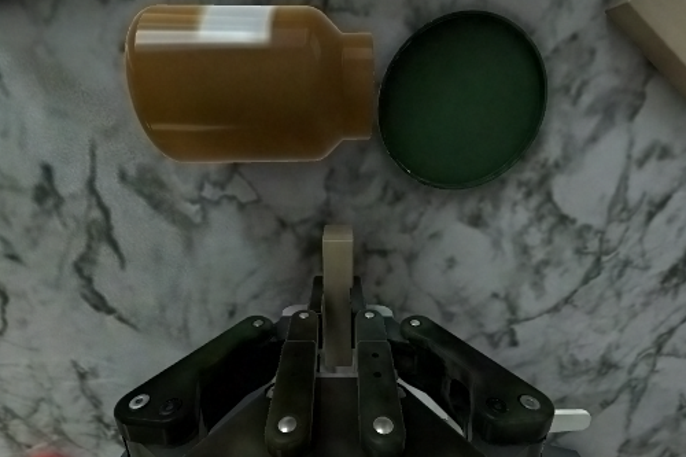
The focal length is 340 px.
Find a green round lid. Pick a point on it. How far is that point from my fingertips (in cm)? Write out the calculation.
Where the fingertips would meet: pixel (338, 293), depth ≈ 19.0 cm
Green round lid: pixel (494, 94), depth ≈ 17.7 cm
Forward = object depth − fingertip depth = 17.7 − 19.0 = -1.3 cm
Right of the fingertips ≈ 8.2 cm
Down from the fingertips ≈ -10.6 cm
Total distance = √(forward² + right² + down²) = √((-1.3)² + 8.2² + (-10.6)²) = 13.5 cm
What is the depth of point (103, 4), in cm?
16.9
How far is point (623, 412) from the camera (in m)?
0.247
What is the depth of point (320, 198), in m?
0.199
